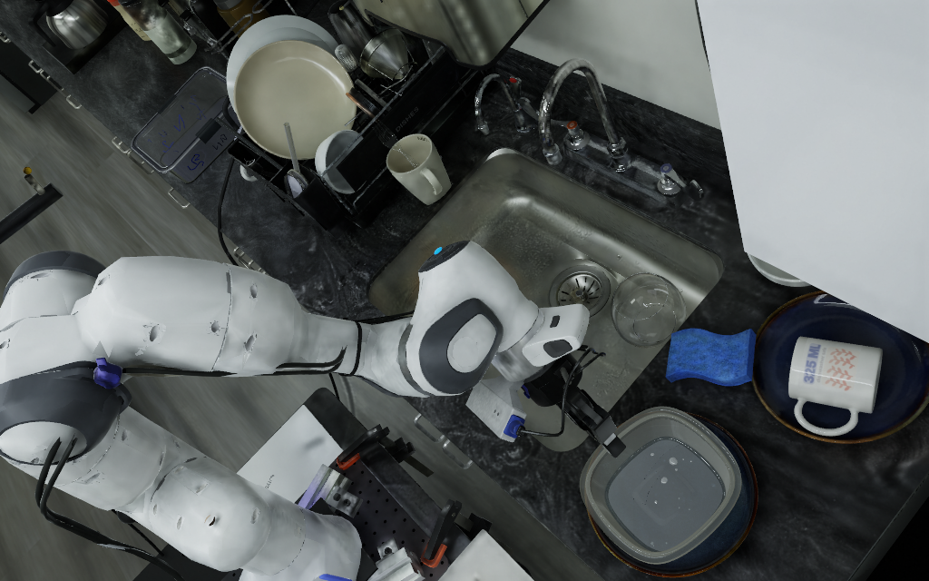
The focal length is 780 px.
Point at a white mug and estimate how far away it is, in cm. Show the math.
Pixel: (818, 359)
Opposite edges: (825, 435), (839, 342)
Size in pixels = √((839 - 825)² + (435 - 342)²) = 94 px
Physical size ≈ 11.7 cm
Distance = focal length · physical size / size in pixels = 780 · 11.7 / 94 = 97.1 cm
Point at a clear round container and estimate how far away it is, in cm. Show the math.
Pixel: (638, 300)
Opposite edges: (622, 337), (669, 281)
Size in pixels = √((669 - 622)² + (337 - 281)²) = 73 px
Physical size ≈ 12.0 cm
Distance = focal length · physical size / size in pixels = 780 · 12.0 / 73 = 128.2 cm
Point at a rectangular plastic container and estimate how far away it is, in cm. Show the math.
Pixel: (613, 484)
Opposite edges: (608, 536), (713, 432)
Size in pixels = √((713 - 608)² + (536 - 432)²) = 148 px
Physical size ≈ 18.5 cm
Distance = focal length · physical size / size in pixels = 780 · 18.5 / 148 = 97.5 cm
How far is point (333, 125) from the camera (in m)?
1.50
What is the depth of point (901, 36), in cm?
37.1
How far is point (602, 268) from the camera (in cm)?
144.2
